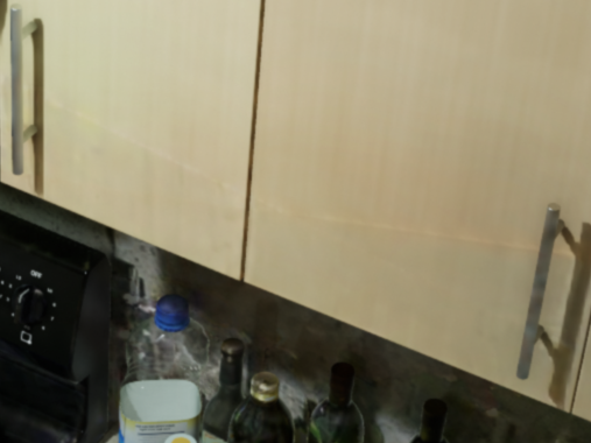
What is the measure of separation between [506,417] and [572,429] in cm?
8.5

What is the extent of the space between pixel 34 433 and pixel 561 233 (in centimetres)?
101.8

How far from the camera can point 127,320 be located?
2.718 meters

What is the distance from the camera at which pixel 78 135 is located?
2.148 meters

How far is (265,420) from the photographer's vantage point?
252.7 centimetres

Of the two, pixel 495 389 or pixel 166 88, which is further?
pixel 495 389

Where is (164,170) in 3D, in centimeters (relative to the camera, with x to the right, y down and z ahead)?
(-13.3, -5.1, 211.3)

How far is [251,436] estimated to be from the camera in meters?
2.533

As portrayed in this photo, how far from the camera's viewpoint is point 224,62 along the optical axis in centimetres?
199.6

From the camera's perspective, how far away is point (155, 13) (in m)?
2.007

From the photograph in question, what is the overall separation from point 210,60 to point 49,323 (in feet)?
2.241

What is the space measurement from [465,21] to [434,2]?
0.033m

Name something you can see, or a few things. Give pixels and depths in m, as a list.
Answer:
- cabinet door (88, 110): 2.121 m
- clear plastic bottle (163, 386): 2.623 m

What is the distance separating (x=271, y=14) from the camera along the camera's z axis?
6.363 ft

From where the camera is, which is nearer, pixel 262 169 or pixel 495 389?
pixel 262 169

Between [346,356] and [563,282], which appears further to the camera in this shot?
[346,356]

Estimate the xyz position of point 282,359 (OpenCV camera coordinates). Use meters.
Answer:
(-0.016, 0.174, 2.620)

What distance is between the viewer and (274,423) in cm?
253.0
